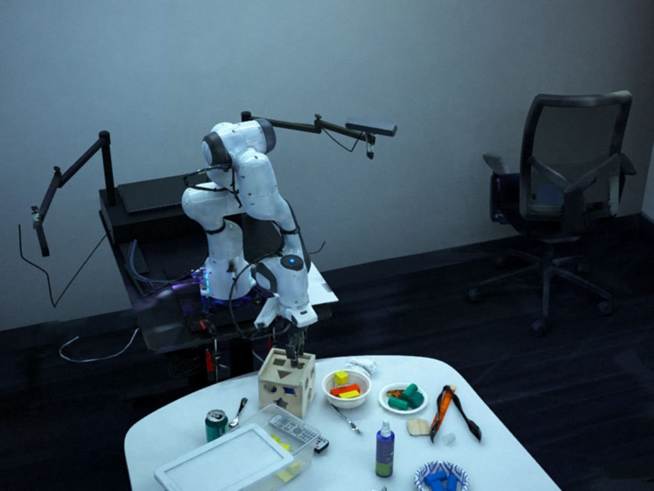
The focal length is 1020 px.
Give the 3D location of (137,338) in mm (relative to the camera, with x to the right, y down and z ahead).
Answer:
(-880, 432, 4752)

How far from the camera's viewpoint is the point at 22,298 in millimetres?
4563

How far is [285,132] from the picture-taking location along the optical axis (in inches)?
182.47

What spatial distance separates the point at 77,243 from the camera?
4.53 metres

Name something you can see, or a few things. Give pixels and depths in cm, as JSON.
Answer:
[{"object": "spray bottle", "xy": [382, 458], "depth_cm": 283.0}, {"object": "white plastic lid", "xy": [250, 447], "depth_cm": 279.7}, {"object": "chair", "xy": [568, 188], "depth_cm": 452.3}]

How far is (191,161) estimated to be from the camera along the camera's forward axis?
4.54 meters

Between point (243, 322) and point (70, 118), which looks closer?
point (243, 322)

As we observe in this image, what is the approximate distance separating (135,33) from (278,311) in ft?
5.57

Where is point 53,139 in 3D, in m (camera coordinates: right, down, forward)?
(-1.139, -0.444, 4.265)

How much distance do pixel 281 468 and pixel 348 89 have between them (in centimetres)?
232.9

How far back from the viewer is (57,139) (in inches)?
168.12

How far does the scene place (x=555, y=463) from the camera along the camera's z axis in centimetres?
402.5

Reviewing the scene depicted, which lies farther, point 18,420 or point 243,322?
point 18,420

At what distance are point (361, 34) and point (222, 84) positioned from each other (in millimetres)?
660

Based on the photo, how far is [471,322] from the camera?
4876 mm

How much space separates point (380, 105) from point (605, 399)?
1.65 m

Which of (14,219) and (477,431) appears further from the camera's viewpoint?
(14,219)

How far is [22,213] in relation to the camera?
437.3 cm
